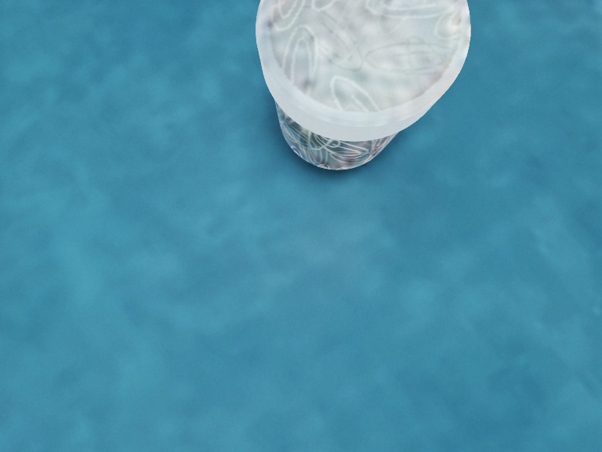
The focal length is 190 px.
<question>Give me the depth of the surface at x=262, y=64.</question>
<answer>around 0.052 m</answer>
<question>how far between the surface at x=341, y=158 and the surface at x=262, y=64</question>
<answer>around 0.038 m</answer>
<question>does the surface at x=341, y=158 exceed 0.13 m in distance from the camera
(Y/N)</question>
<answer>N</answer>
